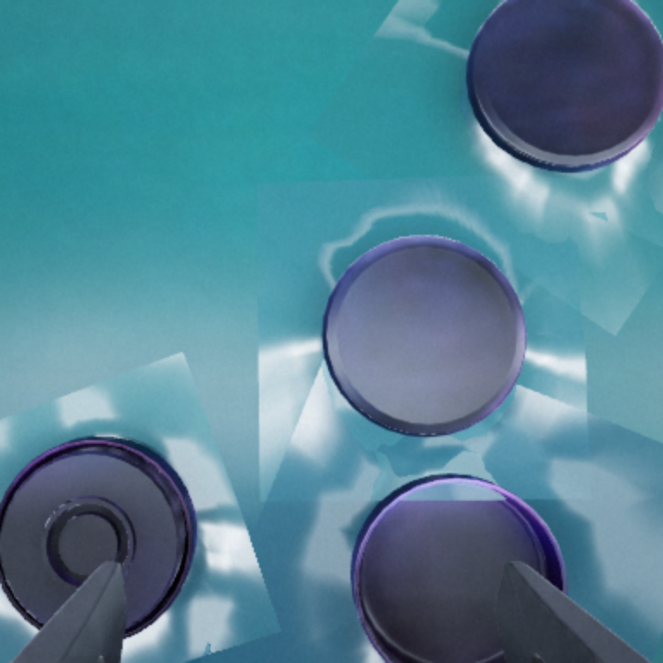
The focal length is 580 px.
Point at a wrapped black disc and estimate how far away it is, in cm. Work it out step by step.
Pixel: (549, 157)
Edges: (395, 6), (645, 168)
Size in the image = √((645 - 395)² + (168 - 6)²) = 298 px
True size ≈ 9.7 cm
Depth = focal length × true size / size in the image = 580 × 9.7 / 298 = 18.9 cm
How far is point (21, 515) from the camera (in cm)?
17.6
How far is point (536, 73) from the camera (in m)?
0.185
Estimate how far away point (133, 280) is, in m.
0.195
